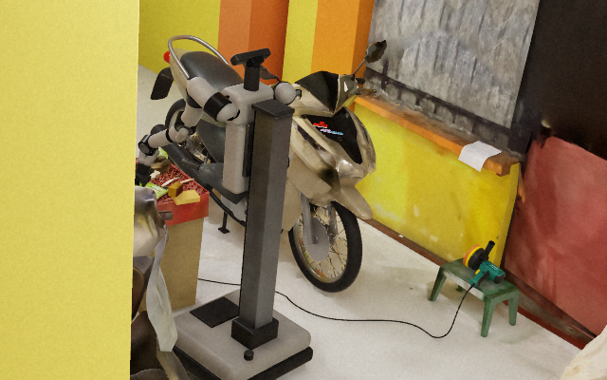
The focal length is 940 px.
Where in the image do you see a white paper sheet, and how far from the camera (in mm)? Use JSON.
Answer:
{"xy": [469, 154], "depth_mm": 4698}

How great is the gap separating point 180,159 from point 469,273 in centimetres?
172.9

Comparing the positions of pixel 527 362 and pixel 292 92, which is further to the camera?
pixel 527 362

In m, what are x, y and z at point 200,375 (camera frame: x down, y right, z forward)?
(0.759, -0.421, 3.862)

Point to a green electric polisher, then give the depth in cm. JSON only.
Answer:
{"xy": [473, 260], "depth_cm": 458.4}

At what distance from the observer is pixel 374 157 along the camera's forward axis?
14.681 ft

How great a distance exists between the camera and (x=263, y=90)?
11.736 feet

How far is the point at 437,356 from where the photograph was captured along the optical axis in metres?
4.306

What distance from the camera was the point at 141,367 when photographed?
332.1 centimetres

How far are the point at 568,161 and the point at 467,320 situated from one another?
90.4 cm

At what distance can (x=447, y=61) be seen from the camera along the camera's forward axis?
4851mm

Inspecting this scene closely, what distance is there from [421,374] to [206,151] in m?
1.977

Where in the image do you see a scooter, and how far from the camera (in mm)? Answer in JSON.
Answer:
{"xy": [336, 131], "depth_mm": 4382}

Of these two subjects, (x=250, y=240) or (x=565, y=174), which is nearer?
(x=250, y=240)

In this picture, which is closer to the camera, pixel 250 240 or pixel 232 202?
pixel 250 240

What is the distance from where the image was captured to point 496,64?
15.164ft

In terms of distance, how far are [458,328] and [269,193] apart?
1.441 meters

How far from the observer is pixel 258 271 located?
3.737 m

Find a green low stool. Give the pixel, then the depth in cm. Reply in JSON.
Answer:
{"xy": [494, 291], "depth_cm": 448.7}

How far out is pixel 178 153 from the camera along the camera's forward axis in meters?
5.277

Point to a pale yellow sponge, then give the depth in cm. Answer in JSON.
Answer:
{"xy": [187, 198], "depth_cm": 405.9}

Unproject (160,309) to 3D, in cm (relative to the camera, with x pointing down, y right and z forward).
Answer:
(39.7, -47.7, 315.0)
